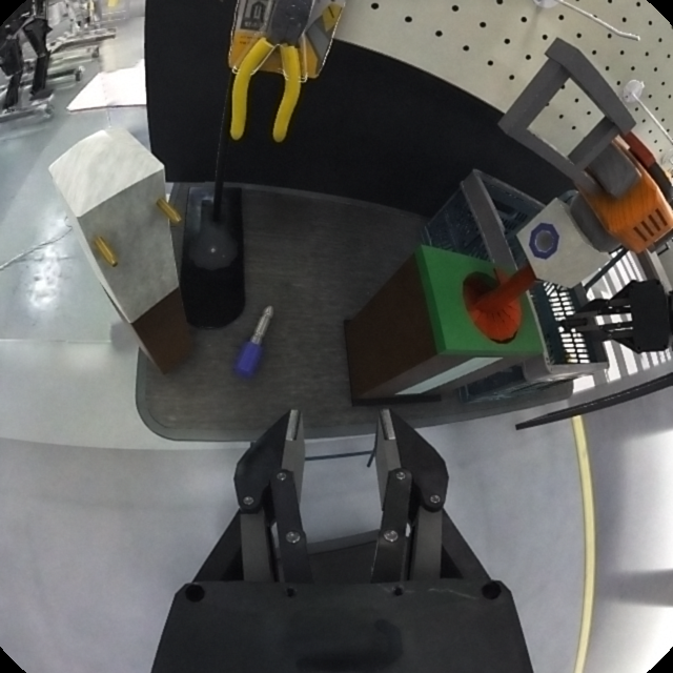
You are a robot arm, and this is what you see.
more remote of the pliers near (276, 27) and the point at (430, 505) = the pliers near (276, 27)
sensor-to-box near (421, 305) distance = 232 mm
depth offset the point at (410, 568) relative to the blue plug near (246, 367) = -222 mm
